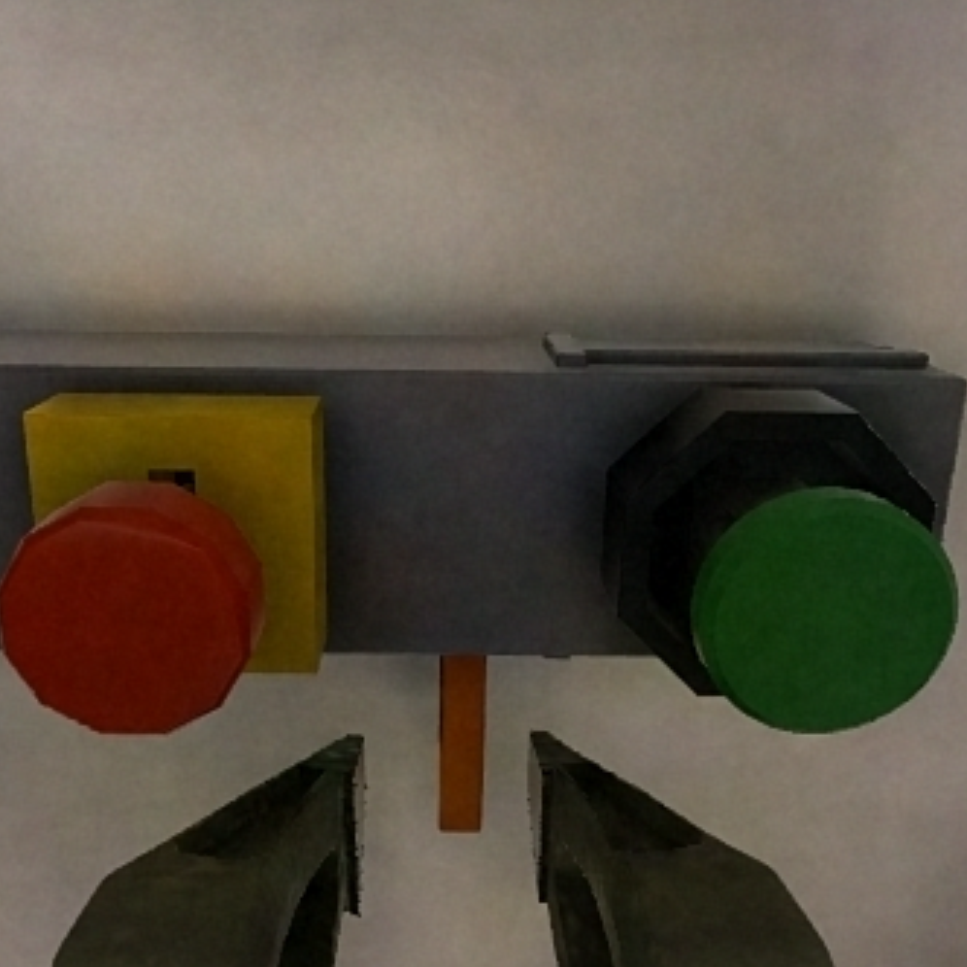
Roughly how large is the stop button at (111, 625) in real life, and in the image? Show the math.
Physical span ≈ 3.1 cm
Endpoints: (25, 684), (244, 537)
Span in pixels = √((244 − 25)² + (684 − 537)²) = 264 px
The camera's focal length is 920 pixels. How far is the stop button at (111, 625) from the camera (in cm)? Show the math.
Depth = focal length × physical span / span in pixels = 920 × 3.1 / 264 = 10.8 cm
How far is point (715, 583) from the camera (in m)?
0.112
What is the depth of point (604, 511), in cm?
14.6
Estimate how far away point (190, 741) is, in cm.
19.8
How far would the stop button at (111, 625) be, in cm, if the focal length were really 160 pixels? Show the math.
Depth = focal length × physical span / span in pixels = 160 × 3.1 / 264 = 1.9 cm
